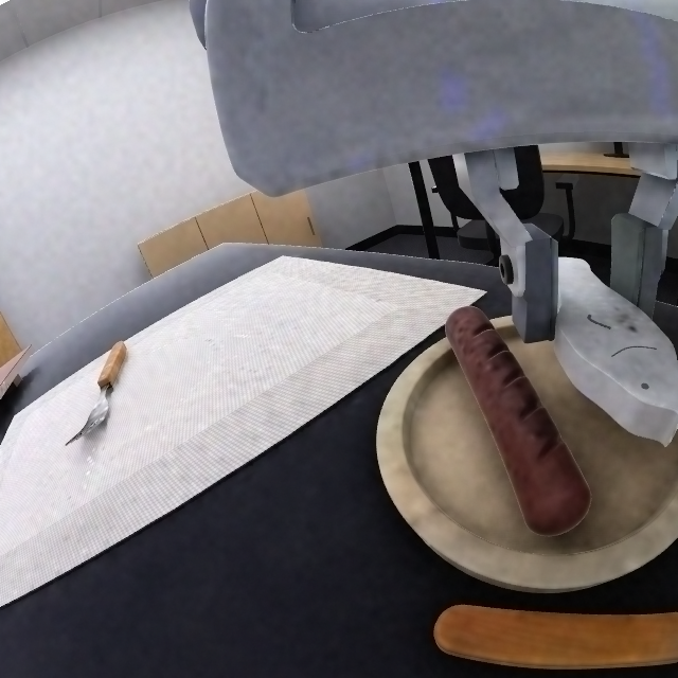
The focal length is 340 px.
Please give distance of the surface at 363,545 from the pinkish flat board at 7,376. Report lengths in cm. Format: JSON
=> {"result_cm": 53.0}
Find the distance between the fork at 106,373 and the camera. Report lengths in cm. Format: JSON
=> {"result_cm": 25.4}
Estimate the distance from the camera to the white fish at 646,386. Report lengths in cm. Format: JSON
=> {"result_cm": 5.8}
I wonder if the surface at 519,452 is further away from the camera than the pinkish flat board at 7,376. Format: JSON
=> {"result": false}
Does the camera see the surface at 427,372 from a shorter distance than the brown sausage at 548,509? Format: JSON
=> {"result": false}
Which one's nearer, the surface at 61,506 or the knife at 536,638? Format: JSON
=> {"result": "knife at 536,638"}
